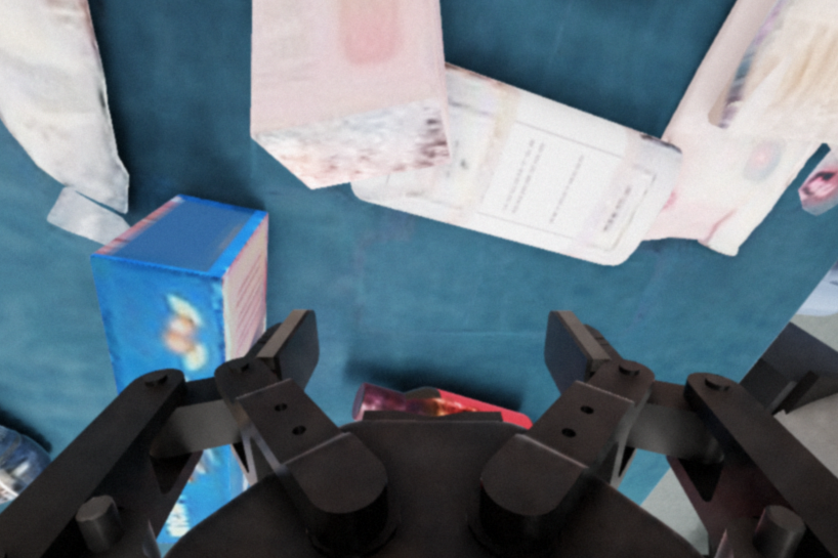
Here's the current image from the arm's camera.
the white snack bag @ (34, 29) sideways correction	left 164 mm
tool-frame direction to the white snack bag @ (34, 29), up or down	up
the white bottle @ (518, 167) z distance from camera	216 mm
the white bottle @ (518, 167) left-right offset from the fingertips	right 47 mm
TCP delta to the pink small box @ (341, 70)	left 32 mm, up 89 mm, forward 18 mm
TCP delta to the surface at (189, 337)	left 114 mm, down 20 mm, forward 27 mm
